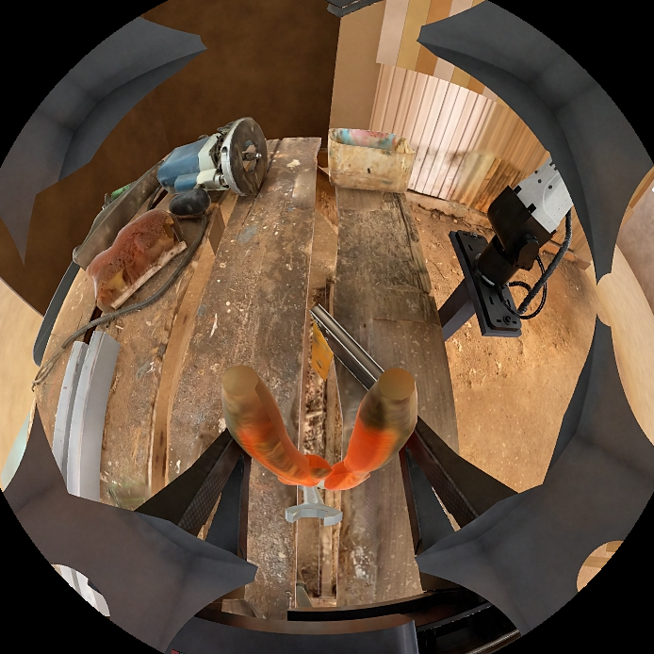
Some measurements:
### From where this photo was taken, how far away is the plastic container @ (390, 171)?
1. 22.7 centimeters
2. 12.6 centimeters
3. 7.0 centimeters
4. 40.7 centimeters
4

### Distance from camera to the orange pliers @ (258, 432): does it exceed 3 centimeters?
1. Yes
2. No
1

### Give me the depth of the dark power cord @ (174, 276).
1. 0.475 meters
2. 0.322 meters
2

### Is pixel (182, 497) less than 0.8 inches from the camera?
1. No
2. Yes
1

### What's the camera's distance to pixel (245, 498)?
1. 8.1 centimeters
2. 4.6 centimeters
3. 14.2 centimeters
1

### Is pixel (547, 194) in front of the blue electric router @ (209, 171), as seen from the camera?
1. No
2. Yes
2

